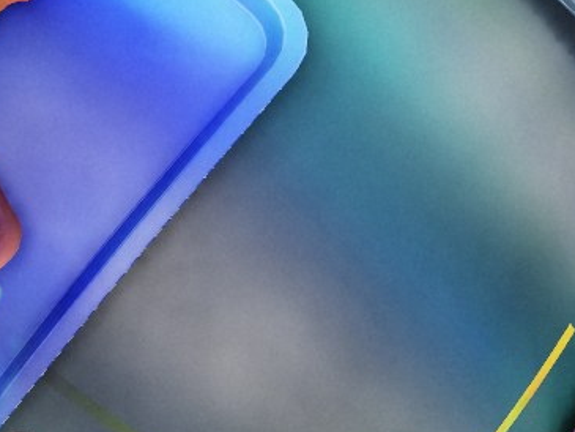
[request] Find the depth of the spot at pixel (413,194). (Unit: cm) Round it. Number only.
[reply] 23
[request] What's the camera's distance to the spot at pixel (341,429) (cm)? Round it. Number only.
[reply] 22
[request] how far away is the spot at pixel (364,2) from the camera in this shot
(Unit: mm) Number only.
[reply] 218
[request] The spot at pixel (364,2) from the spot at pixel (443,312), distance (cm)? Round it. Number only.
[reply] 16
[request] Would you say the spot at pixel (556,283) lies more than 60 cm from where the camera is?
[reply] no
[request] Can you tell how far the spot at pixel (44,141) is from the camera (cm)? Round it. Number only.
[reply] 18
